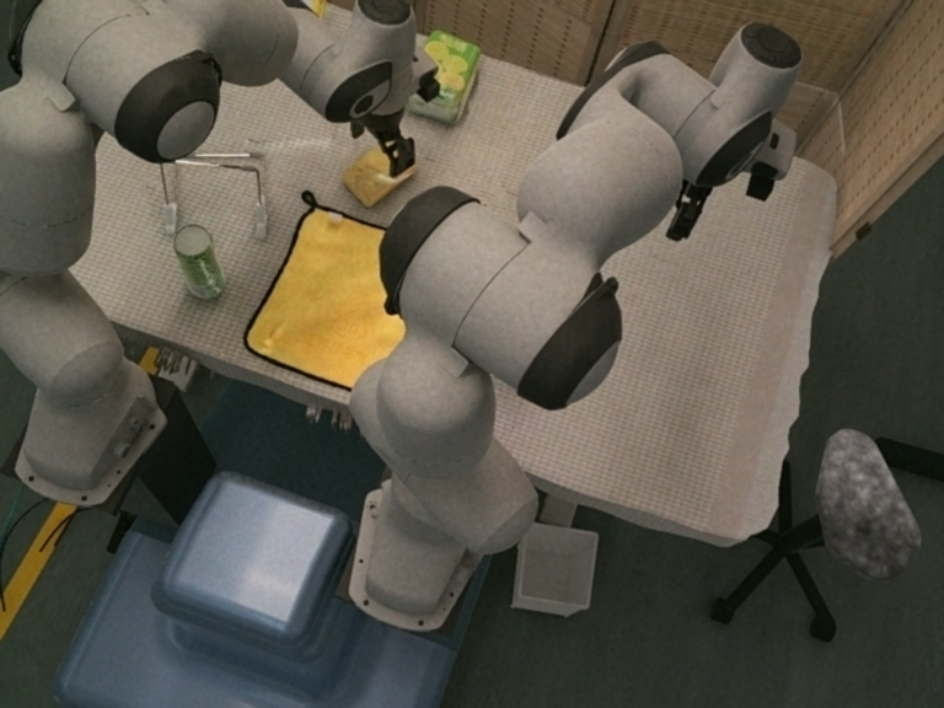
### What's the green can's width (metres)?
approximately 0.06 metres

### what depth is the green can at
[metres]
approximately 1.42 metres

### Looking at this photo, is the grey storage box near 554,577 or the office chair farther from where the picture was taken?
the grey storage box

